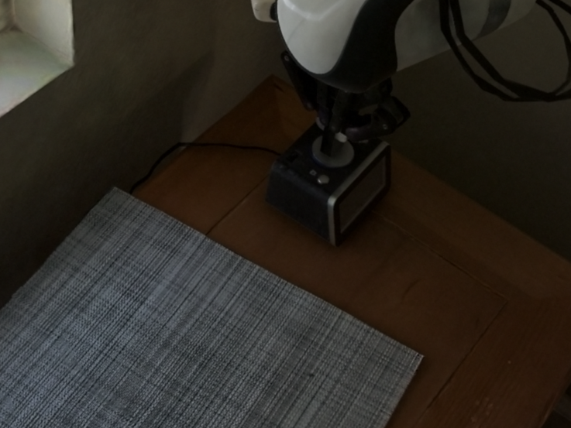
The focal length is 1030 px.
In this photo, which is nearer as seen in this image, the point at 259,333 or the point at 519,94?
the point at 519,94

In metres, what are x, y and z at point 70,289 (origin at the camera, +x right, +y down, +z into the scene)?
(-0.188, 0.066, 0.895)

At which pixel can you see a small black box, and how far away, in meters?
[332, 201], 0.914 meters

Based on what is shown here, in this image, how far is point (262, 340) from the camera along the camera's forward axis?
0.89 metres

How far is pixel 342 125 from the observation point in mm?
891

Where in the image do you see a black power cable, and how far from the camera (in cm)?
(177,145), 101.6 cm

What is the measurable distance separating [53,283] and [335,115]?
28.6 centimetres

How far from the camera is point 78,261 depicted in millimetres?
913

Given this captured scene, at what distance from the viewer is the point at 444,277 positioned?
958 millimetres

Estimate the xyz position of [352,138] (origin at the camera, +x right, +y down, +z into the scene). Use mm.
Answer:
(58, -66, 888)

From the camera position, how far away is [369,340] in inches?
35.49

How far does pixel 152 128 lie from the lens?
110.6 centimetres

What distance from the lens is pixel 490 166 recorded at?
1.34m

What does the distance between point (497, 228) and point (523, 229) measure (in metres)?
0.39

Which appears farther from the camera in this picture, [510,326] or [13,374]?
[510,326]

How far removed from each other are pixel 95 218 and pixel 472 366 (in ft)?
1.20

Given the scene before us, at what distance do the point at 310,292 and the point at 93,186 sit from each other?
0.28 m

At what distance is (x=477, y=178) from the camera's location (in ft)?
4.50

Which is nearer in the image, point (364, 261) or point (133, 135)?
point (364, 261)
